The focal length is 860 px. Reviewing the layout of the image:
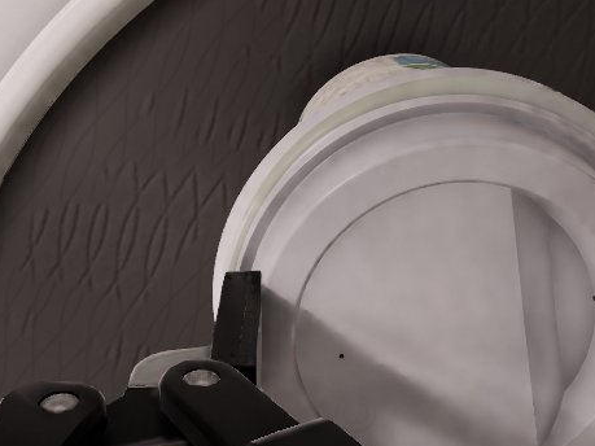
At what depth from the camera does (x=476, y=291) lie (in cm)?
15.5

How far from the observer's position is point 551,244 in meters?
0.159

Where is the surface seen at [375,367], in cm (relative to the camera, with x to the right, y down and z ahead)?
(1.4, 2.7, 16.0)

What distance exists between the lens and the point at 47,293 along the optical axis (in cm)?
29.7

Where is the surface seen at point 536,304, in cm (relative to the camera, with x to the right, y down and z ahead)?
(4.4, 1.5, 15.8)

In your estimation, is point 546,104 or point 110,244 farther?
point 110,244

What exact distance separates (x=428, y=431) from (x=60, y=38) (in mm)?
162

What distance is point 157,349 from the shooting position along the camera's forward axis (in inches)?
11.96

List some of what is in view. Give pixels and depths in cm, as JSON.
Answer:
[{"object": "paper cup", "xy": [499, 88], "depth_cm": 15.1}]

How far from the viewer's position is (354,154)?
151 millimetres

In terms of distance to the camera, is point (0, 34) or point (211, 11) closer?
point (211, 11)

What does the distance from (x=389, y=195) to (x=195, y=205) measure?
148 millimetres

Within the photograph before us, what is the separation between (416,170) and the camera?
0.476 ft

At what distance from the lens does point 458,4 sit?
0.265 meters

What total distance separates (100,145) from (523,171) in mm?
170

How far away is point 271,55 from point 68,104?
6.8 cm

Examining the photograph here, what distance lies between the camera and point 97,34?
26.2 cm

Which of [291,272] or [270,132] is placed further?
[270,132]
